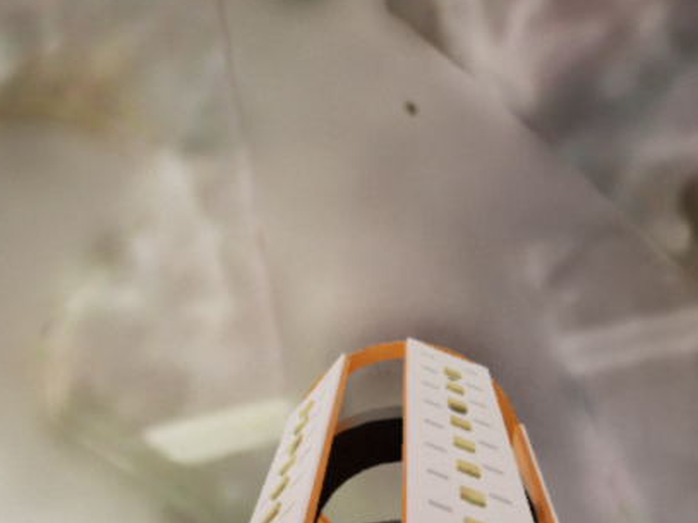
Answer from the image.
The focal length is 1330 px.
<question>Who is nearer to the camera, pixel (489, 448) or pixel (434, 491)? Return JSON.</question>
<answer>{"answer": "pixel (434, 491)"}</answer>
<question>Seen from the camera, which is farther off, pixel (482, 451) or pixel (429, 383)? Return JSON.</question>
<answer>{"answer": "pixel (429, 383)"}</answer>
<question>Is it the case that pixel (410, 414) is closer to the camera than pixel (316, 499)? Return JSON.</question>
<answer>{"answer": false}</answer>
